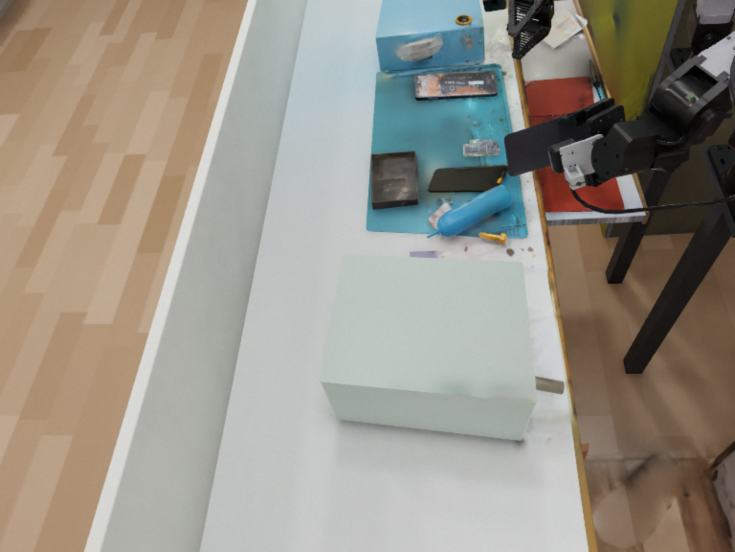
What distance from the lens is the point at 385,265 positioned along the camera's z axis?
0.807 metres

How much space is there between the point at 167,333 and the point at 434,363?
12.38 inches

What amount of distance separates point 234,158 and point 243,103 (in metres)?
0.108

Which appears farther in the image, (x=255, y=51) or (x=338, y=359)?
(x=255, y=51)

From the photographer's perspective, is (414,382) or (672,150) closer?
(414,382)

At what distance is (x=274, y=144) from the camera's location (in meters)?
1.135

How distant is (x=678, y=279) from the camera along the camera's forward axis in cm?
128.0

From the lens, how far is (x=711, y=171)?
42.63 inches

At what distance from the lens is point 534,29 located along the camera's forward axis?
1.118 meters

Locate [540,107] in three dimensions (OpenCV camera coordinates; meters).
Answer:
(0.360, -0.350, 1.224)

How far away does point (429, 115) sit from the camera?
1.176 meters

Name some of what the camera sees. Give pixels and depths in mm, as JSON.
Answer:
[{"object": "black phone screen", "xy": [461, 183], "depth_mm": 1057}, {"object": "dark tray", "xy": [390, 177], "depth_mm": 1086}, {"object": "blue cylinder", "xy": [459, 215], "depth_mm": 975}, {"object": "blue work mat", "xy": [438, 119], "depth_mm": 1167}]

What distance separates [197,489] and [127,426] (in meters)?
0.195

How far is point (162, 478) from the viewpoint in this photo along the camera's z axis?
25.64 inches

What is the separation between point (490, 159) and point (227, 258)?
0.524 m

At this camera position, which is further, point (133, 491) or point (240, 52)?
point (240, 52)

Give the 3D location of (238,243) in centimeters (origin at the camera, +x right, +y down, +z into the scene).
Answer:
(-20.1, -5.0, 92.0)

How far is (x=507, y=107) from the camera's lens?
116.6cm
